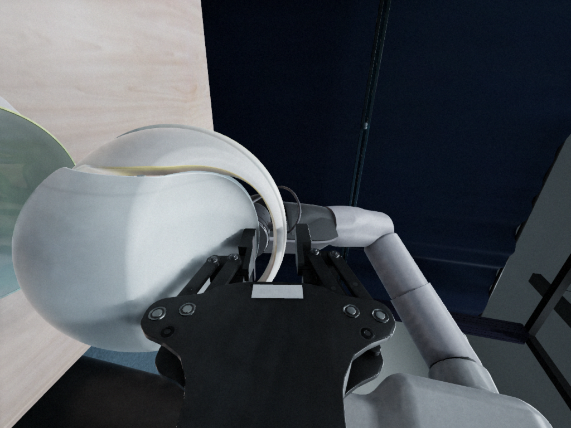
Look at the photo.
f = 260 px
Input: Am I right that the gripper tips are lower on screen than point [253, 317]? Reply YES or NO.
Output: NO
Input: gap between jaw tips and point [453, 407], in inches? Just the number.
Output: 15.1
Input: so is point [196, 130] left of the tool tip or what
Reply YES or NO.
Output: YES
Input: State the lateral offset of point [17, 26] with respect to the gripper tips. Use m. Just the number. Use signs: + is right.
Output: -0.275
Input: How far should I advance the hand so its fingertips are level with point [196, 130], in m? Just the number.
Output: 0.019
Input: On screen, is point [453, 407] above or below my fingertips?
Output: below
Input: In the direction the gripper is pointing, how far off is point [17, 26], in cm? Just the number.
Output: 19.8
